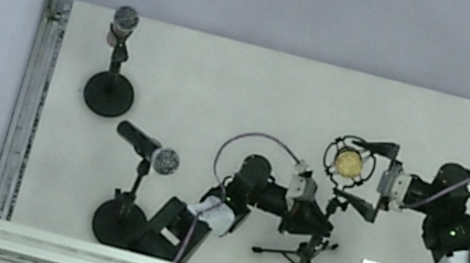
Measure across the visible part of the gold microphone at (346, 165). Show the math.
Real span ≈ 5.0 cm
Edge pixels: (335, 165), (362, 165)
Apparent span = 362 − 335 = 27 px
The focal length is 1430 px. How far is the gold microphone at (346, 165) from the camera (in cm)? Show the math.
Distance = focal length × real span ÷ apparent span = 1430 × 5.0 ÷ 27 = 264.8 cm
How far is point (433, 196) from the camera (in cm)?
241.7
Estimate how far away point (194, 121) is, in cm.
308.7
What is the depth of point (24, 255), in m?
1.818
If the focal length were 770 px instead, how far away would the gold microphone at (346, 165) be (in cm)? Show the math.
Distance = focal length × real span ÷ apparent span = 770 × 5.0 ÷ 27 = 142.6 cm
